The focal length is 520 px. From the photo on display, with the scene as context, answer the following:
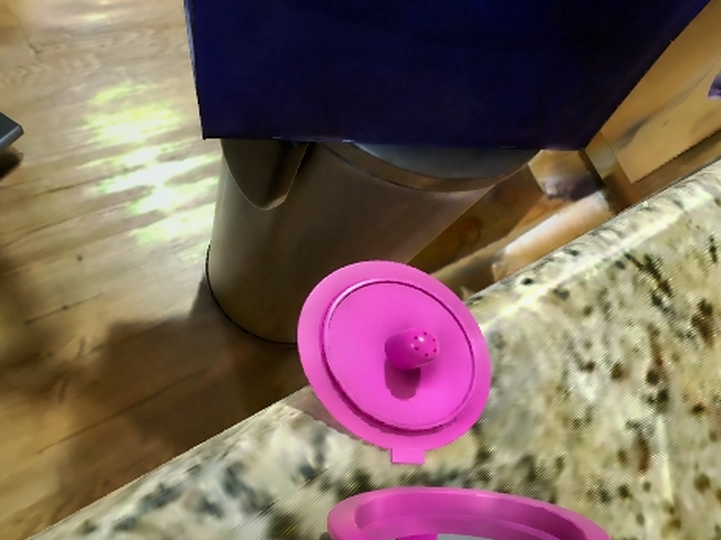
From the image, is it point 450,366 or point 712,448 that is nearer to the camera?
point 450,366

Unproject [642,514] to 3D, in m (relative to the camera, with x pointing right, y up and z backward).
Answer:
(0.080, -0.070, -0.137)

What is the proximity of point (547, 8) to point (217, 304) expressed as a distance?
2.604 ft

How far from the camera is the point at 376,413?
4.76 inches

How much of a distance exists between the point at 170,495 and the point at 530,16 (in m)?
0.299

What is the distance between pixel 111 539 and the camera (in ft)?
0.339

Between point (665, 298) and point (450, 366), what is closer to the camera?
point (450, 366)

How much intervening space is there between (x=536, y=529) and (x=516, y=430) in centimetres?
3.2

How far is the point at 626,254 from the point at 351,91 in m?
0.225

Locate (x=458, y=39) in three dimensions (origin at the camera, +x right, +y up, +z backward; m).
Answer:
(0.058, 0.131, -0.307)

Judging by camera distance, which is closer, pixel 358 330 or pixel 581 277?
pixel 358 330

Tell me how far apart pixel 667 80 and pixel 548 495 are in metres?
1.284

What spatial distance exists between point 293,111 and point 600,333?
0.264 metres

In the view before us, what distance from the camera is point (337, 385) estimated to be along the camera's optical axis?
0.399 feet

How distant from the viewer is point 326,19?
28.9 cm

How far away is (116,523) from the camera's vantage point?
0.348 feet

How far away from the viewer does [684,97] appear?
1116 millimetres

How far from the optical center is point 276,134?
14.78 inches

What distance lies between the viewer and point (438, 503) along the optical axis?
115 mm

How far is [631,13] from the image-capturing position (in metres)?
0.319

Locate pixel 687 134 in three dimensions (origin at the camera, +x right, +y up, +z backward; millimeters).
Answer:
(738, 302, -1135)
